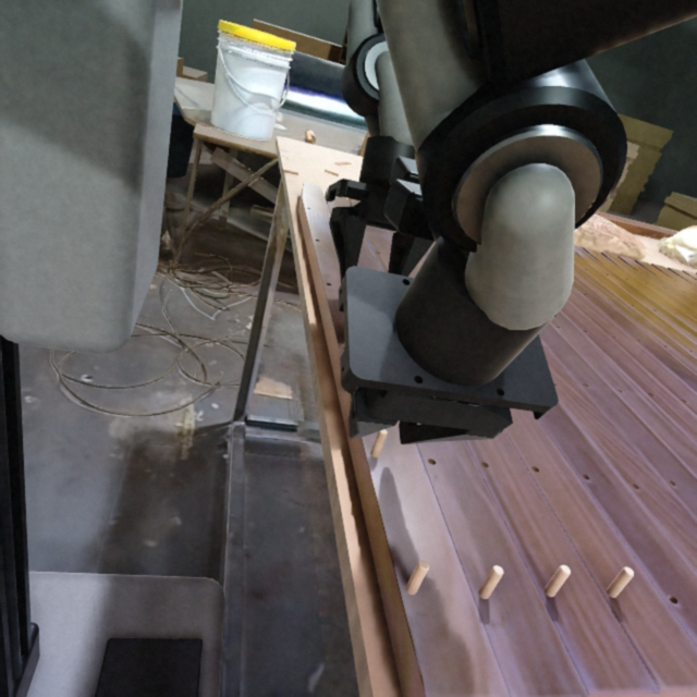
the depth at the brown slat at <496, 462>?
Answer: Approximately 369 mm.
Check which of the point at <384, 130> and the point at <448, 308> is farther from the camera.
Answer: The point at <384, 130>.
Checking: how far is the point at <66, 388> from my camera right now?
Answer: Approximately 1600 mm.
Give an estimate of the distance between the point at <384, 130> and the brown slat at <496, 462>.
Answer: Approximately 295 mm.
